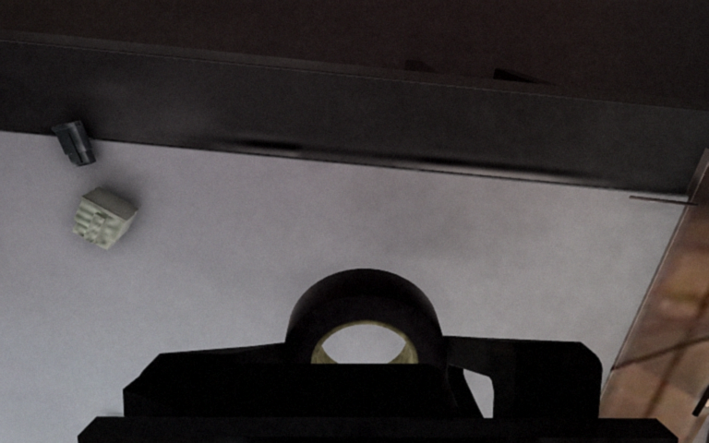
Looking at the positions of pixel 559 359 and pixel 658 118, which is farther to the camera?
pixel 658 118

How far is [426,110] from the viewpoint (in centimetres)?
19.5

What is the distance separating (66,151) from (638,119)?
0.244 m

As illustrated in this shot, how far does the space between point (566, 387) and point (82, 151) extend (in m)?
0.199

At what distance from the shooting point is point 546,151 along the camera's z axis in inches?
7.93

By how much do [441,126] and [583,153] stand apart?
0.065 meters

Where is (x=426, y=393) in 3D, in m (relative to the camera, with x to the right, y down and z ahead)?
(0.014, 0.035, 0.092)

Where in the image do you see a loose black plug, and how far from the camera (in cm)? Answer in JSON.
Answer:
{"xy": [80, 148], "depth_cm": 19.3}

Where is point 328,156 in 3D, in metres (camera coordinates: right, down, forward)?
(-0.012, -0.029, 0.203)

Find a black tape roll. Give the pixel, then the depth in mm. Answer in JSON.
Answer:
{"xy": [352, 295], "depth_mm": 158}

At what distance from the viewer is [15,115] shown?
0.197m

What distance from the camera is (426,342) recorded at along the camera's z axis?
6.51 inches

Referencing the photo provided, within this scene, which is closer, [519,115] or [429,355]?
[429,355]

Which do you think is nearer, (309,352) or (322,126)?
(309,352)

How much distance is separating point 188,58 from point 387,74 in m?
0.084

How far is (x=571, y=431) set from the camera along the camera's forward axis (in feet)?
0.260

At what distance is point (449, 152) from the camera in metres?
0.202

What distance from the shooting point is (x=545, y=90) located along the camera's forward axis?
0.662ft

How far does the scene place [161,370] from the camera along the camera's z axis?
10.3cm
